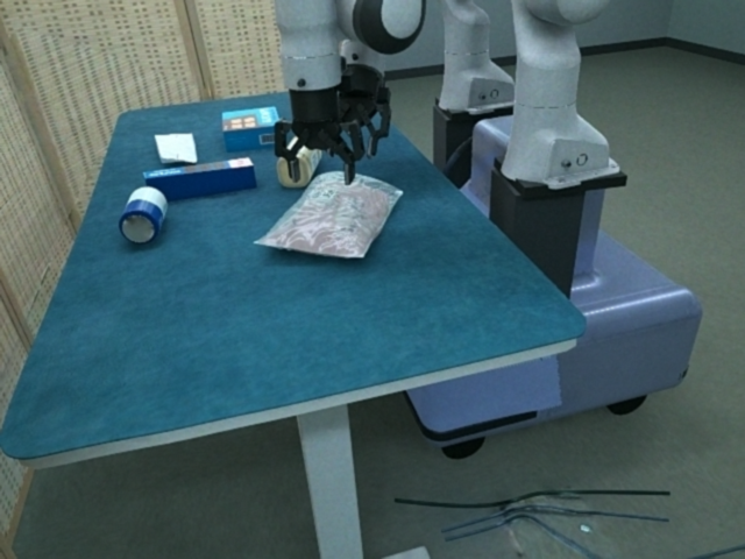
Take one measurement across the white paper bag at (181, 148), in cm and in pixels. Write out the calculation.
Physical span ≈ 8.5 cm
Endpoints: (157, 148), (195, 148)
Span in pixels = 195 − 157 = 38 px
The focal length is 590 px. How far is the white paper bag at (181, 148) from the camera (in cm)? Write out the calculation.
Distance from the camera = focal length × physical span ÷ span in pixels = 590 × 8.5 ÷ 38 = 132.0 cm
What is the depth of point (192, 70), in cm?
190.1
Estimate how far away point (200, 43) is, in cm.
187.2
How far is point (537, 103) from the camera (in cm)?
105.9
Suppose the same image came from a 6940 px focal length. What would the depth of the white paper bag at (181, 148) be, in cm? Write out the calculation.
Distance from the camera = focal length × physical span ÷ span in pixels = 6940 × 8.5 ÷ 38 = 1552.4 cm
